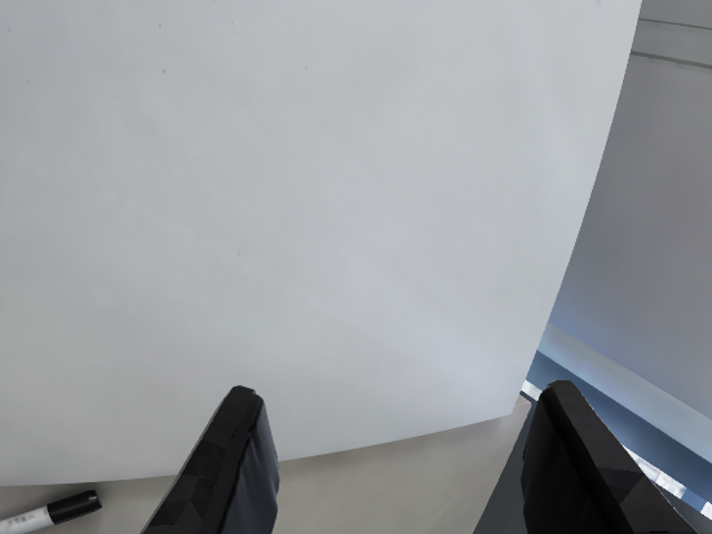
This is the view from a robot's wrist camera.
The spot at (159, 146): less than 10cm from camera? (yes/no)
Answer:
no
Estimate depth: the marker pen seen at (73, 502). Tell me briefly.
Answer:
32.4cm, roughly.
Which is more close to camera, the spot at (427, 285) or the spot at (98, 441)? Tell me briefly.
Answer:
Looks like the spot at (98, 441).
Does the gap between the lens and the spot at (220, 225) exceed 20cm? (yes/no)
Answer:
yes
Depth to the spot at (186, 495), please. Tell me briefly.
Answer:
6.5cm, roughly.
